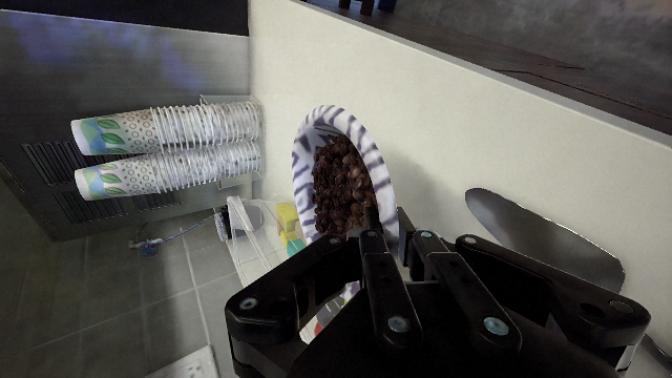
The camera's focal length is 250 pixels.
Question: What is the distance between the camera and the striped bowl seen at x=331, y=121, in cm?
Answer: ~16.7cm.

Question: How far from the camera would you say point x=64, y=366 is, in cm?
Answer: ~46.3cm.

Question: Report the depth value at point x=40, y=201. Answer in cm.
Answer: ~50.3cm.

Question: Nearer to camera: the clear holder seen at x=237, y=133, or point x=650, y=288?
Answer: Point x=650, y=288.

